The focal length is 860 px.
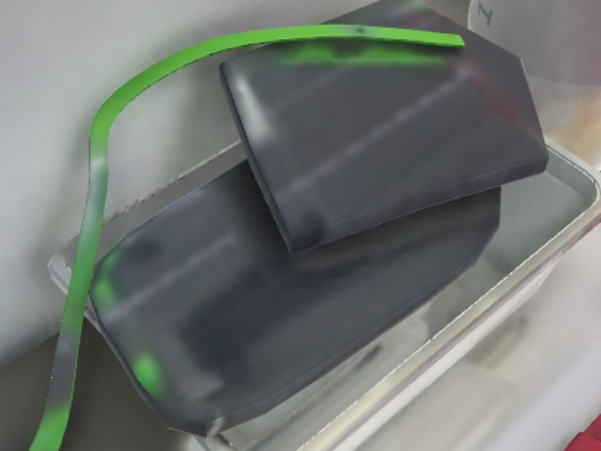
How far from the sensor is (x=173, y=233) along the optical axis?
247mm

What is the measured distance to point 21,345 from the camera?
290 millimetres

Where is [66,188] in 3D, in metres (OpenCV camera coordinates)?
(-0.070, -0.011, 0.261)

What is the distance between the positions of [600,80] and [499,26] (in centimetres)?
4.4

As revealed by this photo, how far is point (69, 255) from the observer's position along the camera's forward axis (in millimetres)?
277

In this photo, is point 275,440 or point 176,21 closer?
point 176,21

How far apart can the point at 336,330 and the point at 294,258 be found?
0.086 ft

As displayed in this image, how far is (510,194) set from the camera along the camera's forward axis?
334mm

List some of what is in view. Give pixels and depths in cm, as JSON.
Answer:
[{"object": "black case", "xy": [256, 288], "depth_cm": 24.6}]

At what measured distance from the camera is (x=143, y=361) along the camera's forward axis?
226mm

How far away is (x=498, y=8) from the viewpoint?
33.1 cm

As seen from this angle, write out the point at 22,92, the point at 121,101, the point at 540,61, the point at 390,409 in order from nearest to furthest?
the point at 22,92
the point at 121,101
the point at 390,409
the point at 540,61

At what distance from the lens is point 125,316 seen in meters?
0.231

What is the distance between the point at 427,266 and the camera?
0.261 metres

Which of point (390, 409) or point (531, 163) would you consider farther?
point (390, 409)

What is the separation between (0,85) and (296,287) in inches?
3.78

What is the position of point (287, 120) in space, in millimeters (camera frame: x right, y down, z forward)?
(-4, -30, 250)

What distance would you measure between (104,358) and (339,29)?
0.130 meters
